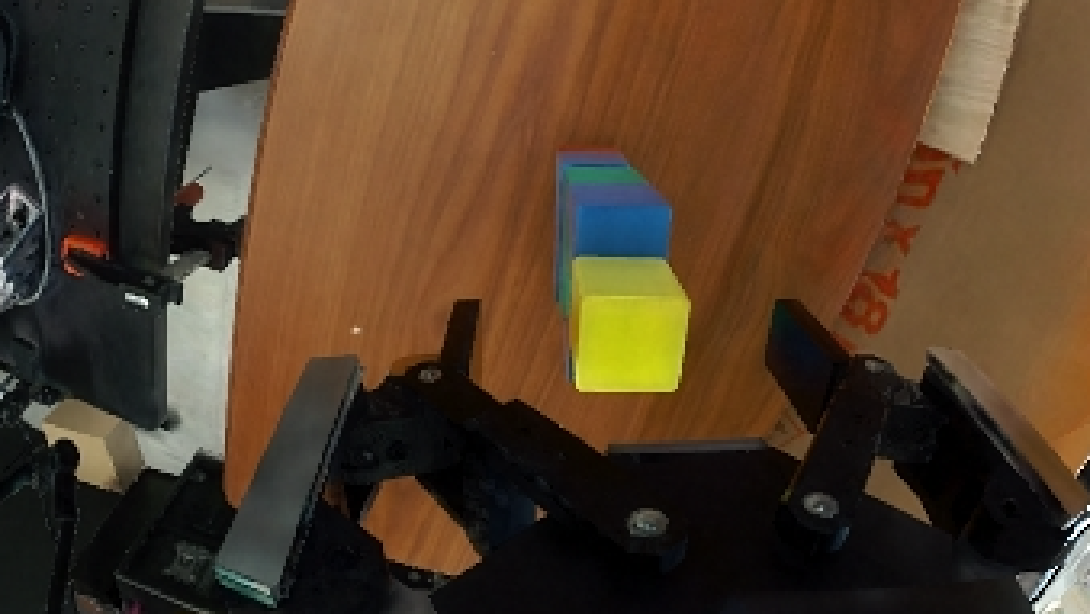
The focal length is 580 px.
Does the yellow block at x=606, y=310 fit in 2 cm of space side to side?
nope

